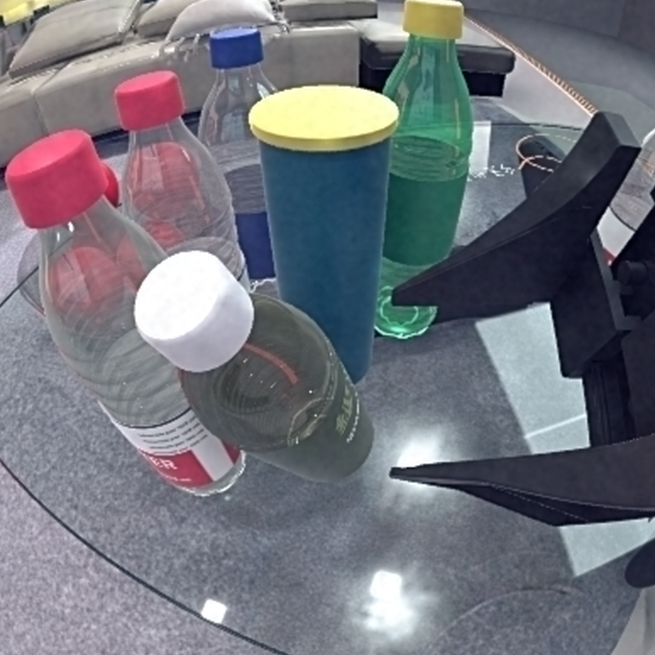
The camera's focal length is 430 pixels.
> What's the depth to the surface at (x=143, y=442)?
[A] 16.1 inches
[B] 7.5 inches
[B] 7.5 inches
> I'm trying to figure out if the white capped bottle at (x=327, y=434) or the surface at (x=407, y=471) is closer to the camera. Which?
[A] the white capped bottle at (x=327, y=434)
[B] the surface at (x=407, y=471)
[B] the surface at (x=407, y=471)
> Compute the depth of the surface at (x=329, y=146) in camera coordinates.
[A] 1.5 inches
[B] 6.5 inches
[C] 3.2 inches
[B] 6.5 inches
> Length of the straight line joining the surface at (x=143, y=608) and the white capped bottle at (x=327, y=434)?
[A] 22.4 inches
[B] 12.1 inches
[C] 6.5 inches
[A] 22.4 inches
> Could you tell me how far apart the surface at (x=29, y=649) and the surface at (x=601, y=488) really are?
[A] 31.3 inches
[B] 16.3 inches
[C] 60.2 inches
[A] 31.3 inches
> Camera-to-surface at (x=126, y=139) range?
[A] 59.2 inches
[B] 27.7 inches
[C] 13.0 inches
[A] 59.2 inches
